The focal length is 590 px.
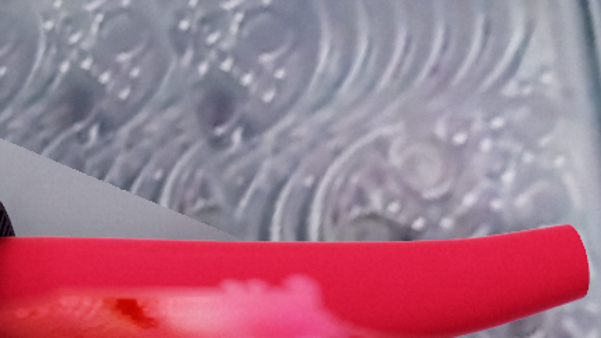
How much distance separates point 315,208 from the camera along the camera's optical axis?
19.0 centimetres

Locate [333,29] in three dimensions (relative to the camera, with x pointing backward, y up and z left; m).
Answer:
(-0.203, 0.045, -0.009)

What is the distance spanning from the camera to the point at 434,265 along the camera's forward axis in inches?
5.70

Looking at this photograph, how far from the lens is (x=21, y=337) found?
134mm

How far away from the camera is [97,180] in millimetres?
194

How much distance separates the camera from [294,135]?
0.641 ft

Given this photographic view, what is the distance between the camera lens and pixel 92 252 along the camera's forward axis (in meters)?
0.14

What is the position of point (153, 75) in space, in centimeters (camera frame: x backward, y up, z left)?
(-20.2, 3.2, 5.1)

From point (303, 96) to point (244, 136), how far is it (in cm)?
2.3

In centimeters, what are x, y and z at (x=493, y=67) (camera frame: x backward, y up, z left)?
(-19.8, 3.1, -5.8)

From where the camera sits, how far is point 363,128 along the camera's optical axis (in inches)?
7.68

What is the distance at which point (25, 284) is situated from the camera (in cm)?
13.7

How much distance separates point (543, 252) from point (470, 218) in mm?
40

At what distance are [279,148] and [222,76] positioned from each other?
3.2 centimetres

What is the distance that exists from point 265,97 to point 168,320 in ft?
0.29

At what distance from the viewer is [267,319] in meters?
0.14
